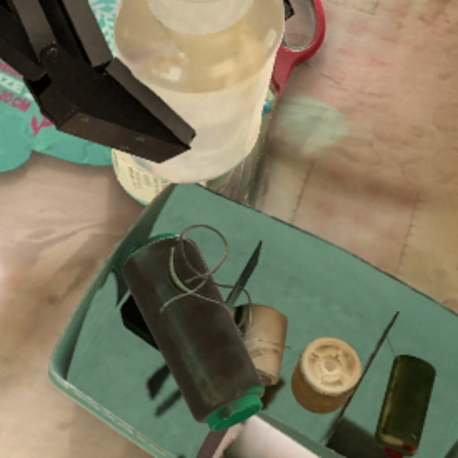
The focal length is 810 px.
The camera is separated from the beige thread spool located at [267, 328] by 48.9 cm.
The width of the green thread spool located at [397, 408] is 2.5 cm.
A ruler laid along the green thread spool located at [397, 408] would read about 6.0 cm.
